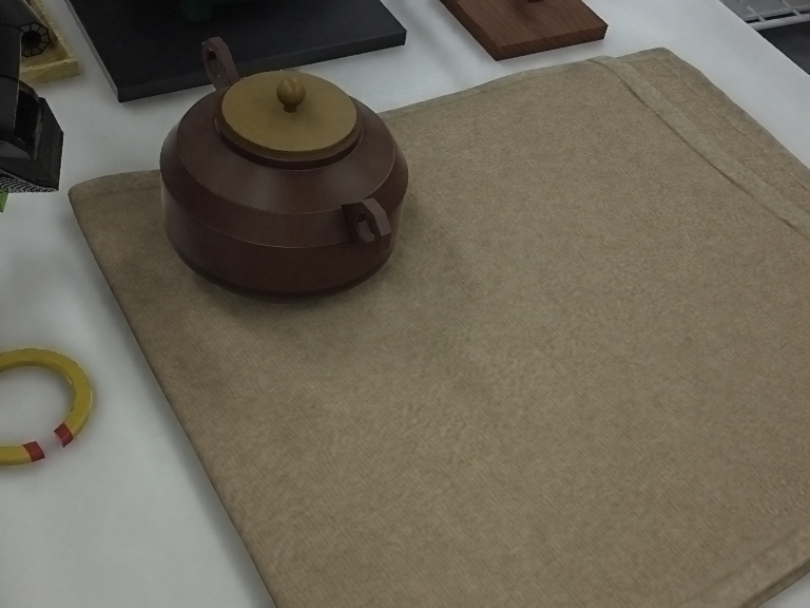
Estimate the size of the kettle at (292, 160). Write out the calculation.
True span ≈ 10.7 cm
Opposite edges: (239, 295), (324, 80)
Span in the image = sqrt((324 - 239)^2 + (295 - 80)^2) = 231 px
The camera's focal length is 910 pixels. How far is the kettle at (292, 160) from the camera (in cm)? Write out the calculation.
Distance from the camera = focal length * true span / span in the image = 910 * 10.7 / 231 = 42.2 cm
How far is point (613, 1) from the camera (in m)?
0.68
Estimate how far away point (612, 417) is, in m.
0.41
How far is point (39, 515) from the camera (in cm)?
35.7
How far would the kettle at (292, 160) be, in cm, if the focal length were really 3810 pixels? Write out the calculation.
Distance from the camera = focal length * true span / span in the image = 3810 * 10.7 / 231 = 176.5 cm
